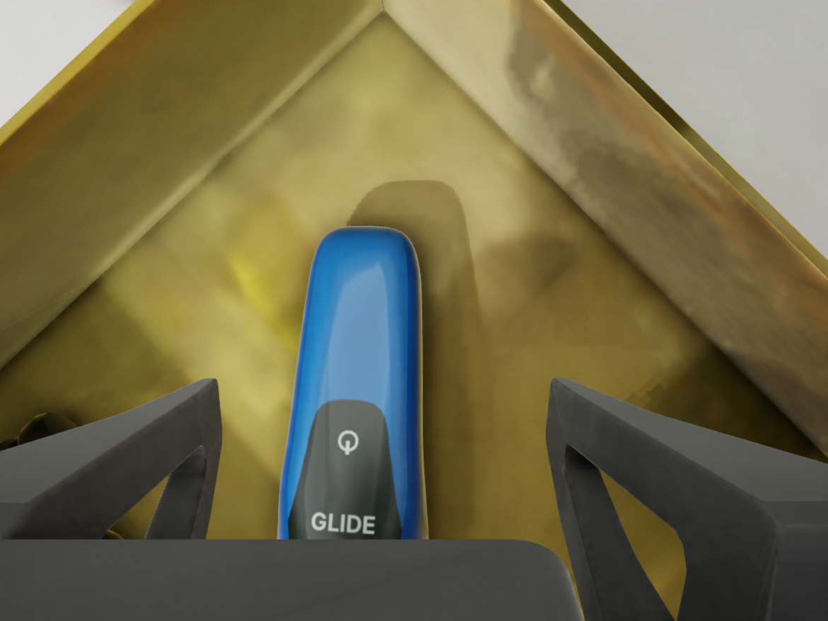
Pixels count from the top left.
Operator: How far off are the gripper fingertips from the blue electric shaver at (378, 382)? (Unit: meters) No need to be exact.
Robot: about 0.10 m
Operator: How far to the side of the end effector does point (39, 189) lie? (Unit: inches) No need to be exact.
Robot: left: 4 in
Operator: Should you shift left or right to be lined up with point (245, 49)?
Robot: left
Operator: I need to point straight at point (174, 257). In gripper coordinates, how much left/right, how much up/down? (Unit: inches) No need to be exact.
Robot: left: 3 in, down: 1 in
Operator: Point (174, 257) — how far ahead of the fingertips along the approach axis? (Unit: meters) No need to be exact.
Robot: about 0.15 m
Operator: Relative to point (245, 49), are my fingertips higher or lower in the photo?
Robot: lower
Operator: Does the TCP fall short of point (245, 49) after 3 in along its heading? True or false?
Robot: true
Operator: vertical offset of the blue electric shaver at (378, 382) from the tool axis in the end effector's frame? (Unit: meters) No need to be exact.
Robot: down: 0.05 m
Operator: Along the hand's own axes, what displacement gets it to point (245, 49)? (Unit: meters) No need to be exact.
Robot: left: 0.04 m, up: 0.05 m, forward: 0.12 m
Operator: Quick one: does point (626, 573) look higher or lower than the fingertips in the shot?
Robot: lower
